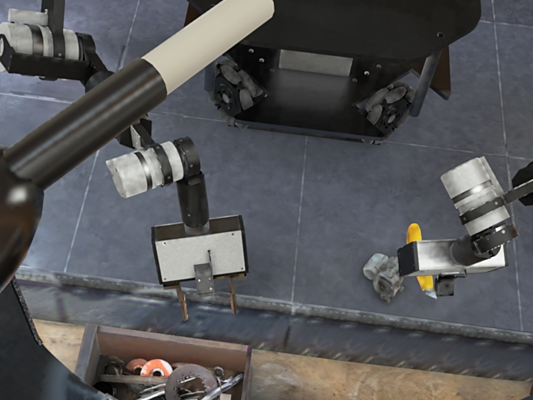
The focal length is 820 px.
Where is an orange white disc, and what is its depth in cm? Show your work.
Pixel: (158, 364)
Edge pixels: (142, 366), (172, 369)
Size in pixels = √((172 - 142)² + (369 - 366)²) = 30 px
True size ≈ 5.4 cm
Depth = focal length · true size / size in pixels = 820 · 5.4 / 30 = 147.6 cm
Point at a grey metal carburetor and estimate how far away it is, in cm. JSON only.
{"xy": [389, 285], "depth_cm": 144.6}
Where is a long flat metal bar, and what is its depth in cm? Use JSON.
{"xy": [129, 379], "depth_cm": 149.2}
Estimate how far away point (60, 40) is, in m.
1.302
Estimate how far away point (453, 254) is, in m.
1.177
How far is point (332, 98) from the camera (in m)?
1.520
